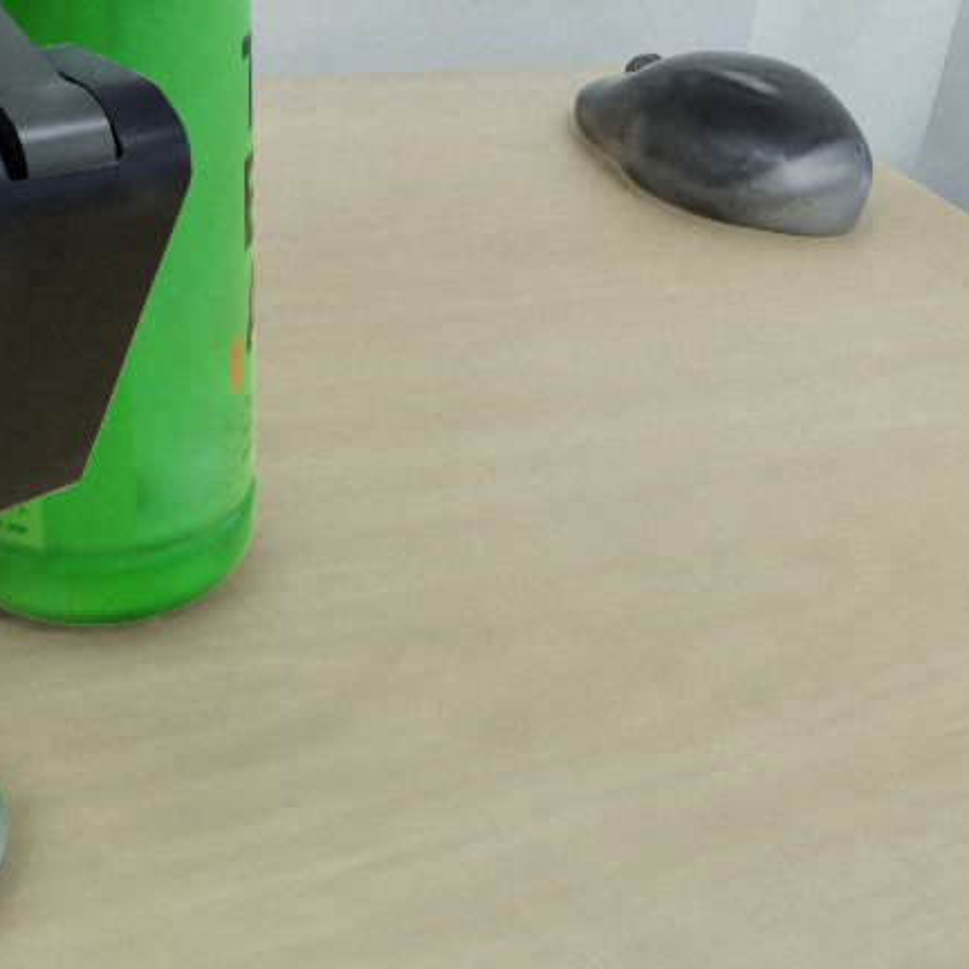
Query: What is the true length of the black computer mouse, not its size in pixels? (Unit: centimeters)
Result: 11.5 cm.
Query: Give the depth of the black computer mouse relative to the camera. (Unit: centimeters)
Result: 52.6 cm.
